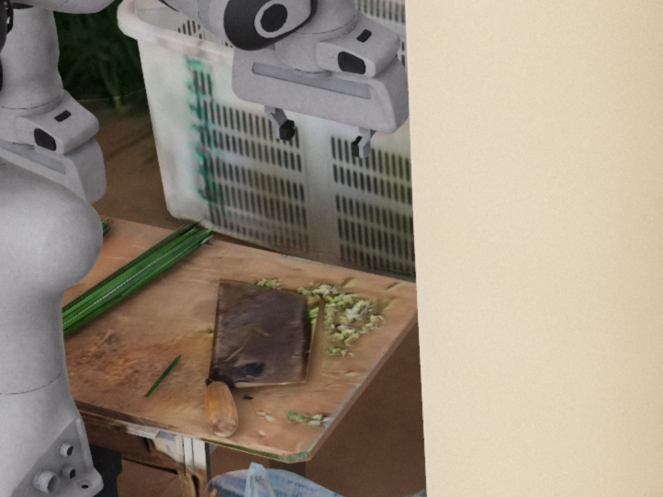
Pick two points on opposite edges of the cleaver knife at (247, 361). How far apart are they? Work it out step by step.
True size ≈ 11.5 cm
Edge pixels: (211, 355), (306, 372)
Size in pixels = sqrt((306 - 211)^2 + (372 - 355)^2) = 97 px
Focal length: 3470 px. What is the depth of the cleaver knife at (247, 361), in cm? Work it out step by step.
Distance from the camera = focal length * true size / size in pixels = 3470 * 11.5 / 97 = 411.4 cm
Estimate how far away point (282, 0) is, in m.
3.556
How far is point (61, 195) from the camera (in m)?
3.553
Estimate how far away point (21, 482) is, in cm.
369.1
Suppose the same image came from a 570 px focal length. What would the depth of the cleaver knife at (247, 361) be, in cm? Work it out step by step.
Distance from the camera = focal length * true size / size in pixels = 570 * 11.5 / 97 = 67.6 cm
